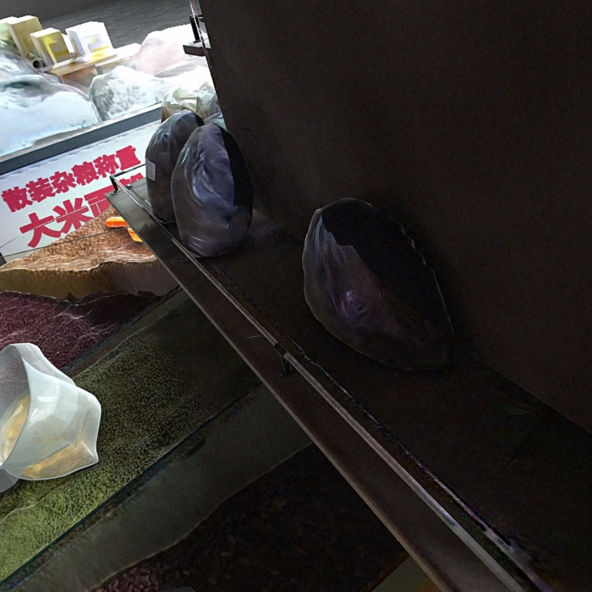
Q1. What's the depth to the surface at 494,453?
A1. That's 17.9in.

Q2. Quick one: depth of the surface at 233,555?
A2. Somewhere near 28.0in.

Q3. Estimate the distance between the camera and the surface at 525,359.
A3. Looks like 18.9in.

